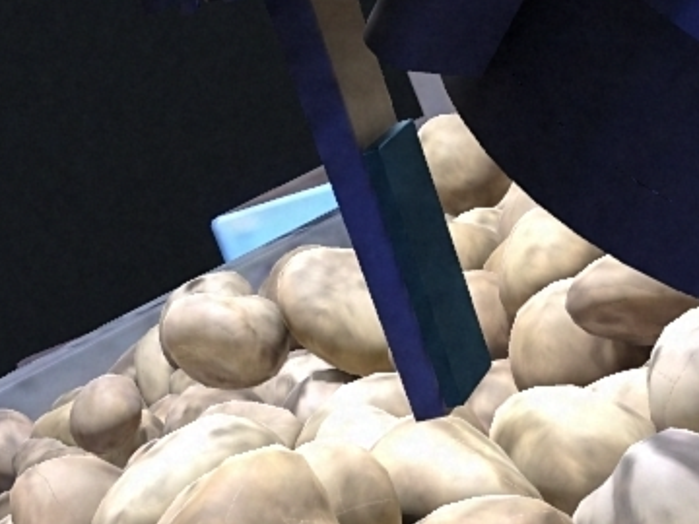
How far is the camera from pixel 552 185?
0.232 meters

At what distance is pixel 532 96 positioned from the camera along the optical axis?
0.231 meters

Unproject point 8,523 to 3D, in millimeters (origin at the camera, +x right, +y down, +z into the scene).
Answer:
(-127, 98, 837)

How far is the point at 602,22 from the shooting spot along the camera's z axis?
0.730 ft

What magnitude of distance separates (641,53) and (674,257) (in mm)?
22

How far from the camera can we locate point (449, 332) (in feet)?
1.267

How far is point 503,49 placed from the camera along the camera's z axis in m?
0.233

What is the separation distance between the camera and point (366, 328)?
810mm

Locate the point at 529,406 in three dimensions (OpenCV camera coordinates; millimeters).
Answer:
(46, 37, 590)

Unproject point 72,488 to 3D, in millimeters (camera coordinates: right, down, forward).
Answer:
(-92, 76, 749)

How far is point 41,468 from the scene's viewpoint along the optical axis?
0.756m

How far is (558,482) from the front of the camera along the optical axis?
1.869ft

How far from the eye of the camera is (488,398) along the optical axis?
0.745 metres
